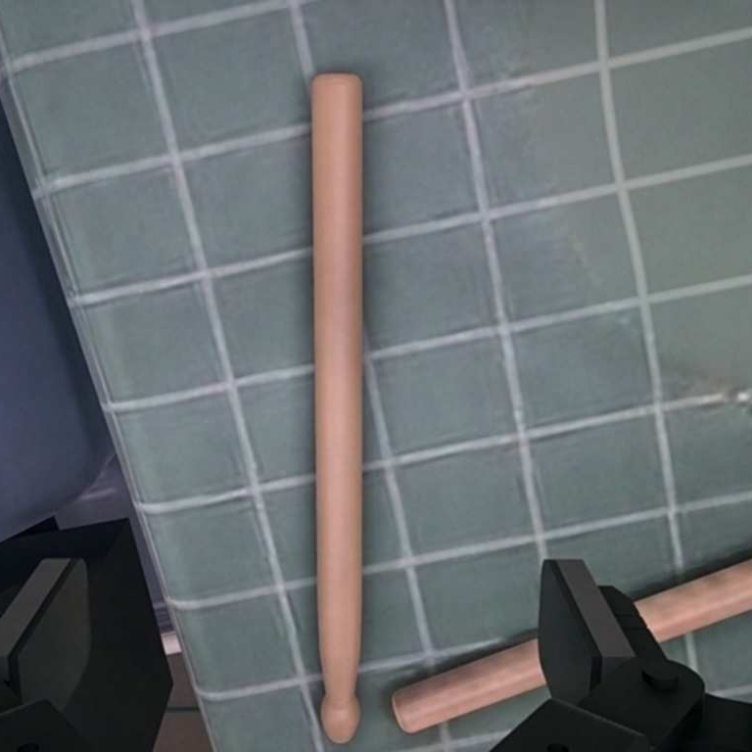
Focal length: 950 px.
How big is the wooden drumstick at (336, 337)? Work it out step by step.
True size ≈ 23.2 cm
Endpoints: (336, 73), (336, 743)
Size in pixels = 743 - 73 = 670 px
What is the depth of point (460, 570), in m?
0.347
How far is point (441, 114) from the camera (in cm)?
30.8
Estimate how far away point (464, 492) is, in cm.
34.0
